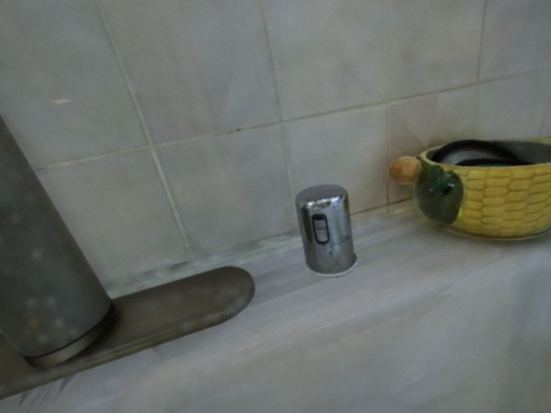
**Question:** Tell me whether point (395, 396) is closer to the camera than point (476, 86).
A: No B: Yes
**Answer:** B

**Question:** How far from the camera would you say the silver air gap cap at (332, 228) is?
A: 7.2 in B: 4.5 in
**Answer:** A

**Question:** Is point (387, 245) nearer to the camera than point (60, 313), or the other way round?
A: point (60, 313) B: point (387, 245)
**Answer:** A

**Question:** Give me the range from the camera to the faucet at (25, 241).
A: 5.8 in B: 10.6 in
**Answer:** A

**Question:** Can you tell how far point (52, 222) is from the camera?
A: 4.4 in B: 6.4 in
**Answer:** B

